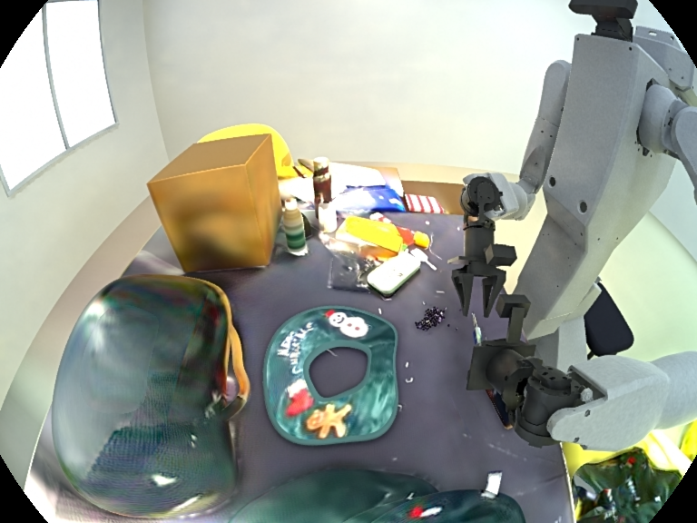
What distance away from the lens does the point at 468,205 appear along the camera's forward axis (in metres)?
0.458

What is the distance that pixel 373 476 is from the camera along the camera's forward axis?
350mm

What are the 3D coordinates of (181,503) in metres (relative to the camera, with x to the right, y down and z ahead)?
(-0.274, 0.398, 0.265)

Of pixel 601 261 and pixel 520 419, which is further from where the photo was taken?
pixel 601 261

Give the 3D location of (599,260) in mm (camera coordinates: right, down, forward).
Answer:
(676, -4, 521)

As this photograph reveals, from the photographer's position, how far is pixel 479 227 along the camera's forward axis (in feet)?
1.464

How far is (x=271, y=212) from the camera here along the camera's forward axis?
80.1 cm

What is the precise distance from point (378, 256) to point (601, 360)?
60.3 cm

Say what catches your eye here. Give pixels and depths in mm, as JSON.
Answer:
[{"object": "pale rounded rectangular block", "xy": [406, 268], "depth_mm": 708}, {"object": "carton", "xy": [237, 195], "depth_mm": 601}, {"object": "clear plastic bag", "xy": [346, 277], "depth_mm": 713}, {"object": "yellow container", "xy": [386, 242], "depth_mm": 767}]

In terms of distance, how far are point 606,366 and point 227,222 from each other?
0.775 m

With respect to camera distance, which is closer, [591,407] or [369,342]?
[591,407]

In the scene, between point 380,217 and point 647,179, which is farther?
point 380,217

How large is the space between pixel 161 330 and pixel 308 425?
1.101ft

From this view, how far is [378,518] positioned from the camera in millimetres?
273

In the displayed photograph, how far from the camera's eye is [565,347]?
0.781m

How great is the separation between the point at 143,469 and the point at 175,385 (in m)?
0.174

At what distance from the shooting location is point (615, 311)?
855 mm

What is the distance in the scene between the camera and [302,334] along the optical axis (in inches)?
22.53
